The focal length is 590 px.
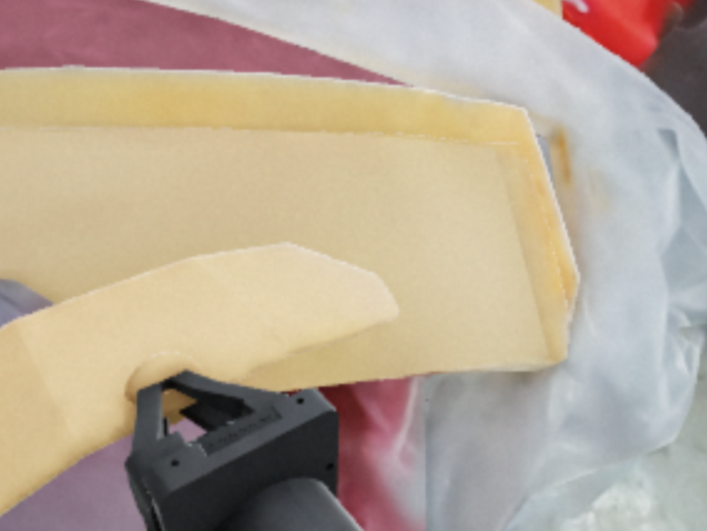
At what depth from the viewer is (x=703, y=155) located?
0.73 m

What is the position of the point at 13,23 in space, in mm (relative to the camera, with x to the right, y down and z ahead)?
(-383, -262, 700)

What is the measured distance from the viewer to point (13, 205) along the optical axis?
1.832ft

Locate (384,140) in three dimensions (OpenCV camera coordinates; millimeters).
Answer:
(33, -129, 672)

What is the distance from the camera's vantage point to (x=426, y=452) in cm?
63.1

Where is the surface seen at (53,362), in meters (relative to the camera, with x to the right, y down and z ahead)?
(-0.144, 0.049, 0.276)

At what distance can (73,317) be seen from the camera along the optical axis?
310mm

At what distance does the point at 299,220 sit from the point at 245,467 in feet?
1.48

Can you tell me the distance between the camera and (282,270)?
0.36 metres

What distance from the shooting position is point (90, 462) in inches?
17.47

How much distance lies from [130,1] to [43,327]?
0.59 meters

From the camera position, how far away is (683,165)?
2.426ft

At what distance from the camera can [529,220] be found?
27.76 inches

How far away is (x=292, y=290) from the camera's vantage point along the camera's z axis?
341 millimetres
